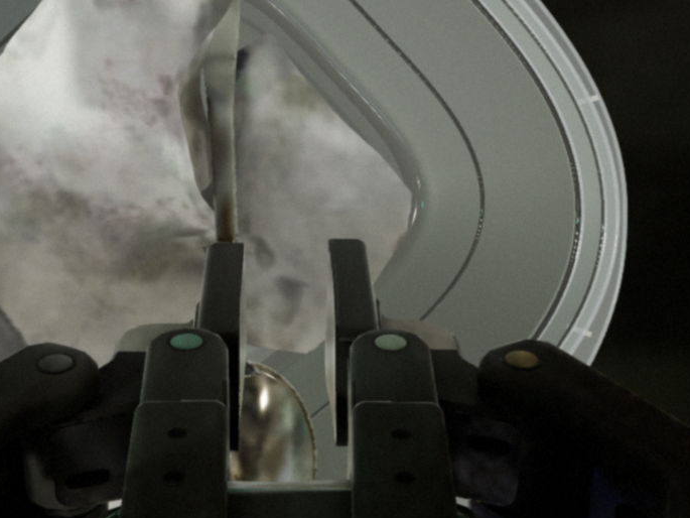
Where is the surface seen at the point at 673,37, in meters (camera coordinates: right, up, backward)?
(0.092, 0.062, -0.338)

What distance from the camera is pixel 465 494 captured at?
6.93 inches

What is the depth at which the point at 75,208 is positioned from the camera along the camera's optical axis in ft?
0.95

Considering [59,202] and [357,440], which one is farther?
[59,202]

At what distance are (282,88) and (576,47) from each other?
0.09 m

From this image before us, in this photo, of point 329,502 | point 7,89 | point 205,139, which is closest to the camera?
point 329,502

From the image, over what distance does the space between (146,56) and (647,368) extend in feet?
0.56

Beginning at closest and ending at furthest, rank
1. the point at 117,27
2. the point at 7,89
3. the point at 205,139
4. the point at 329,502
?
the point at 329,502 → the point at 117,27 → the point at 7,89 → the point at 205,139

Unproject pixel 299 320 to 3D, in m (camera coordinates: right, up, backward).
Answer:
(-0.012, -0.016, -0.305)

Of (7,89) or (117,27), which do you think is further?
(7,89)

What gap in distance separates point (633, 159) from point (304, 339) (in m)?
0.11

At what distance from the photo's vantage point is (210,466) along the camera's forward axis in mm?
140

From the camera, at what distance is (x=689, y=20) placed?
0.34m

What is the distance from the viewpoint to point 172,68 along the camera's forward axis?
0.27 meters

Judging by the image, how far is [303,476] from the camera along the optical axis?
0.27 meters

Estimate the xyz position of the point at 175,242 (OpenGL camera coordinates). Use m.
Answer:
(-0.044, 0.004, -0.309)

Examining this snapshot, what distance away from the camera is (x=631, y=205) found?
0.34m

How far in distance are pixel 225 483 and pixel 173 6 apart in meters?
0.15

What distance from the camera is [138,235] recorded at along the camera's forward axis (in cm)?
30.2

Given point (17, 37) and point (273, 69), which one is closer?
point (17, 37)

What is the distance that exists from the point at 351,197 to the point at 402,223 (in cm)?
1.7

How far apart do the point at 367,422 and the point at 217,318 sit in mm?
45

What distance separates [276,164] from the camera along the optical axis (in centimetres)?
31.4
